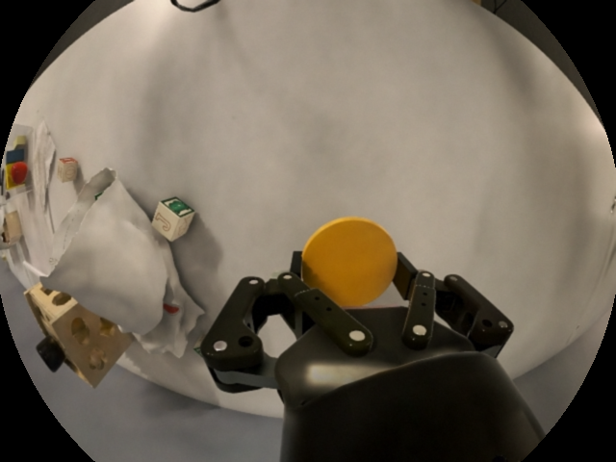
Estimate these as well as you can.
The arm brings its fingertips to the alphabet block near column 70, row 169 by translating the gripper three hundred ninety-six millimetres to the left, one hundred ten millimetres up and thirty-seven millimetres forward.
